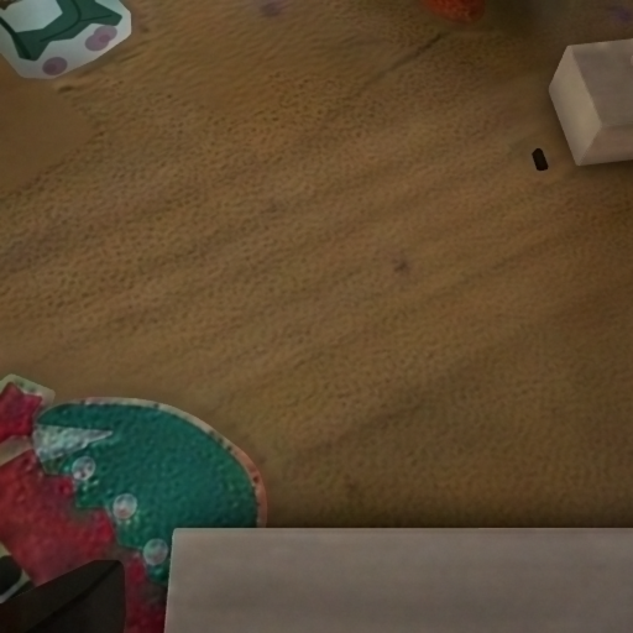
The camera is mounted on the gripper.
How far must I push the gripper forward so the fingertips line up with point (21, 113)? Tell me briefly.
That'd be 2.8 inches.
How far away from the viewer does point (95, 176) sit? Tell me briefly.
It's roughly 5.8 inches from the lens.
Compared with the jaws, is point (303, 333) on the left or the right? Tell me briefly.
Easy: left.
How far do the fingertips need to slide left or right to match up with point (21, 113)? Tell me briefly.
Close to 3.5 inches left.
Left of the end effector or right of it, where's point (95, 176)? Tell me briefly.
Going by the photo, left.
depth from camera for point (303, 333)
Tell me briefly.
Approximately 5.1 inches.
